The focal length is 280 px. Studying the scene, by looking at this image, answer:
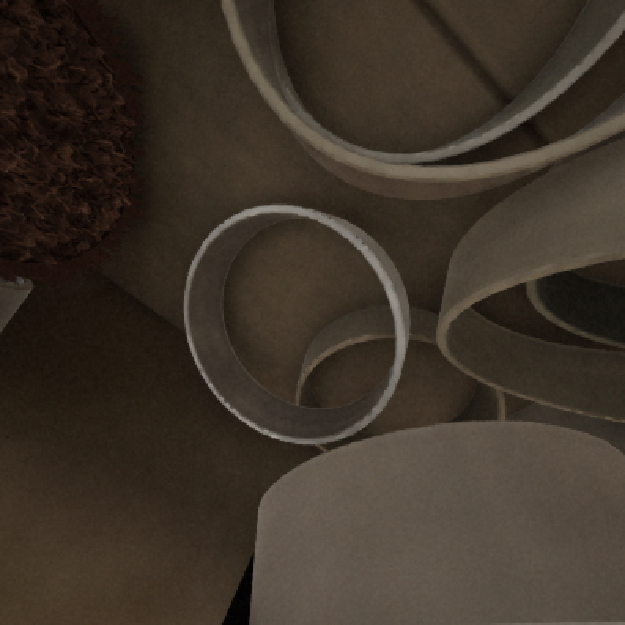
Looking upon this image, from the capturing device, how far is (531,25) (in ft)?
0.29

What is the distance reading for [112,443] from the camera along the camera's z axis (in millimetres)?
98

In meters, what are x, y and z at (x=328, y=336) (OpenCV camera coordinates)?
(0.005, 0.011, 0.129)

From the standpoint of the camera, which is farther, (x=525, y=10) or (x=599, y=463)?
(x=525, y=10)

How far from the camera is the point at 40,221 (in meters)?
0.08

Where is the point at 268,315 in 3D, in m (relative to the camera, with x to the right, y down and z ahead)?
(-0.025, 0.002, 0.143)

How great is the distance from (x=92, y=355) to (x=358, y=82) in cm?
14.8

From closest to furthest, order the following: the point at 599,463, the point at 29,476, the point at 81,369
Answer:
1. the point at 599,463
2. the point at 29,476
3. the point at 81,369

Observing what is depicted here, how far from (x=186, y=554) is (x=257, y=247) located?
0.397 feet

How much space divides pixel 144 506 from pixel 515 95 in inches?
7.21

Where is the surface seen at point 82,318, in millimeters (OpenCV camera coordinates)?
(-110, 3, 121)

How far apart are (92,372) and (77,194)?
70 mm

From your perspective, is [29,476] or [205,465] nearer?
[29,476]

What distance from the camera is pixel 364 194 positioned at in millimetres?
112

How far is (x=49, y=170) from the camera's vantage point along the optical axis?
0.08m

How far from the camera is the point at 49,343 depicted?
0.10 metres

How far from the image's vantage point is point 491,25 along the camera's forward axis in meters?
0.09

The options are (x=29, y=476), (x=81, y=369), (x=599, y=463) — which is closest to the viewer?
(x=599, y=463)

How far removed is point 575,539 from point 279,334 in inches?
4.82

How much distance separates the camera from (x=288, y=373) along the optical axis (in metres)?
0.16

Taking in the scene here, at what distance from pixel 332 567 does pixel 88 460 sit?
96 mm

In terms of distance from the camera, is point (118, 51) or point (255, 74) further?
point (118, 51)

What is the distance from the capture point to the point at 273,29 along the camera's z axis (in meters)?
0.09
